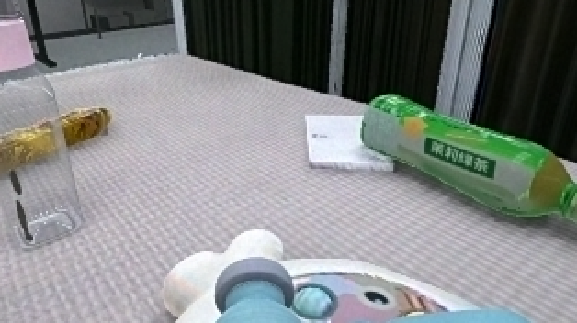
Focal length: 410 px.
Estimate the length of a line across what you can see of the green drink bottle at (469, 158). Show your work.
Real size ~ 6.3 cm
Edge pixels: (459, 190), (481, 126)
Size in pixels = sqrt((481 - 459)**2 + (190 - 126)**2) = 68 px
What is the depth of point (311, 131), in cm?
53.0
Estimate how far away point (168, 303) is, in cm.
24.5
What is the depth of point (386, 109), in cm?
43.3
